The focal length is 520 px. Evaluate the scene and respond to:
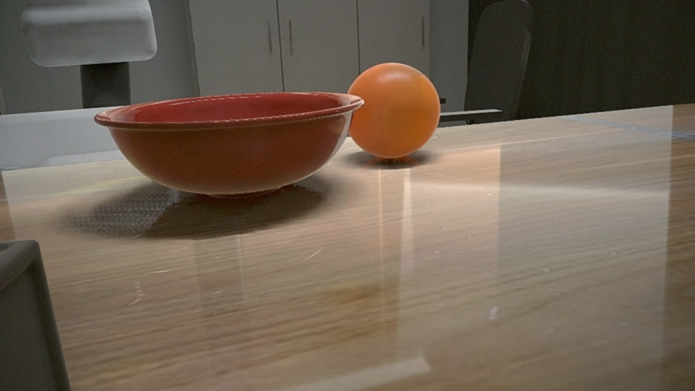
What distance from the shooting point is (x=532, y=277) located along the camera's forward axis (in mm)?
196

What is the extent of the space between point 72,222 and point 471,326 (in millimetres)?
230

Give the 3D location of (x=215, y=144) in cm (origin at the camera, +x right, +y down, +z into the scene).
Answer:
(-6.7, -2.6, 26.2)

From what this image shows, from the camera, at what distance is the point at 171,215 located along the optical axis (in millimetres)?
292

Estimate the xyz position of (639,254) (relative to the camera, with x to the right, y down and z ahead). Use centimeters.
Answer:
(12.0, 2.4, 21.2)

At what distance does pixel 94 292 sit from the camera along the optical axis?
20.0cm

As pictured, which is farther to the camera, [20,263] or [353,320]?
[353,320]

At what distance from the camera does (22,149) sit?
689mm

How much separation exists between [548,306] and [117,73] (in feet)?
2.49

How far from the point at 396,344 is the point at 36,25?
29.11 inches

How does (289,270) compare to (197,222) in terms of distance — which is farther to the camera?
(197,222)

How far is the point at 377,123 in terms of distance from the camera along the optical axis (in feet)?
1.24

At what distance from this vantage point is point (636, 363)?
0.14 metres

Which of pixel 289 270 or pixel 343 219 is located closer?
pixel 289 270

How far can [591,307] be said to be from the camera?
0.17 m

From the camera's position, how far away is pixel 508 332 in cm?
16.0

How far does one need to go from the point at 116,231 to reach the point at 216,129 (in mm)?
76
